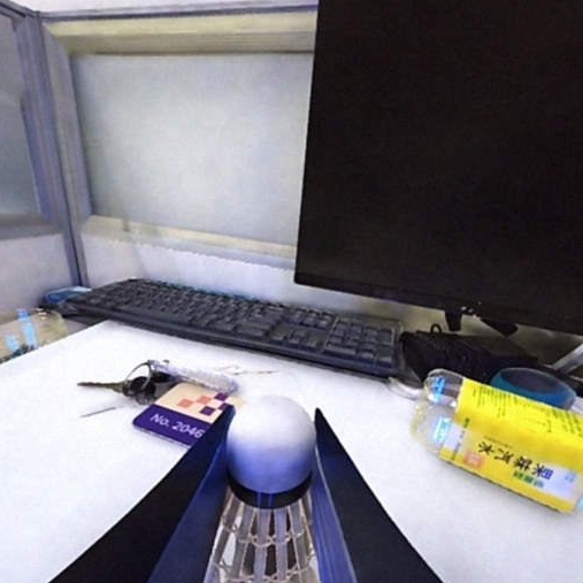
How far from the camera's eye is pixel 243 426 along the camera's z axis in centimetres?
8.2

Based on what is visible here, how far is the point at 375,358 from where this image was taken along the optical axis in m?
0.34

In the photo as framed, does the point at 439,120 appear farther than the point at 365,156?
No

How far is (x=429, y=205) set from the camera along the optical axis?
0.31m

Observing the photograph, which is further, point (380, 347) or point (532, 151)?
point (380, 347)

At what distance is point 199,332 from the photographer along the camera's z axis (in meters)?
0.38

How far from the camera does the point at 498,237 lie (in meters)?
0.30

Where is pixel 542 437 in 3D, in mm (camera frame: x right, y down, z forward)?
(159, 94, 195)

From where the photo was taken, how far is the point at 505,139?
0.28m

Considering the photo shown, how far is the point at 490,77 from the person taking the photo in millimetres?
279

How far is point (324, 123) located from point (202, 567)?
35.0 cm

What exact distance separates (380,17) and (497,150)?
15.0cm

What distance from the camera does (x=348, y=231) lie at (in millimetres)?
347

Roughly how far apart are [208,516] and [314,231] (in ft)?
1.02

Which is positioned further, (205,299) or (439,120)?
(205,299)

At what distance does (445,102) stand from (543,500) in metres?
0.32

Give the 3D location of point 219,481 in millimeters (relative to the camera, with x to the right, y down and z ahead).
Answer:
(-19, 50, 80)
